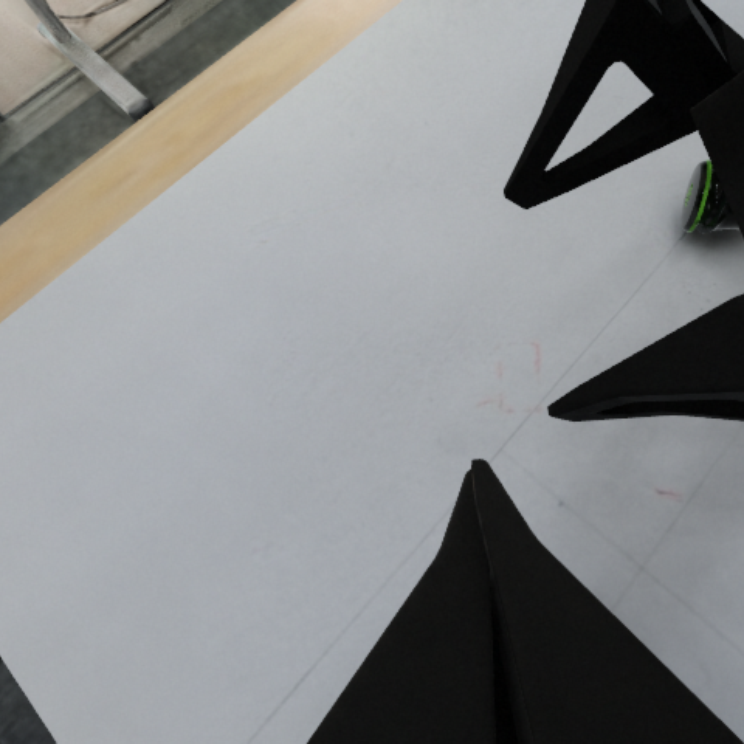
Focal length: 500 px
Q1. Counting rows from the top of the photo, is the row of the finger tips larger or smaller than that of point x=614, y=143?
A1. Larger

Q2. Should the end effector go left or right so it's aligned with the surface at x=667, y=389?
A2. Right

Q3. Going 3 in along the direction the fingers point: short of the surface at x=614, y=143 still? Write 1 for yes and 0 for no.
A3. 1

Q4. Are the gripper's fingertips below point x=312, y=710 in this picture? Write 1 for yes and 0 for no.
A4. 0

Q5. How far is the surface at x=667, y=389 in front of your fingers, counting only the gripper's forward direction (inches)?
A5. 0.7 in

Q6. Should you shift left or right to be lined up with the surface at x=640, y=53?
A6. Right

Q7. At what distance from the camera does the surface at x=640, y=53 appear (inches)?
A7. 6.0 in

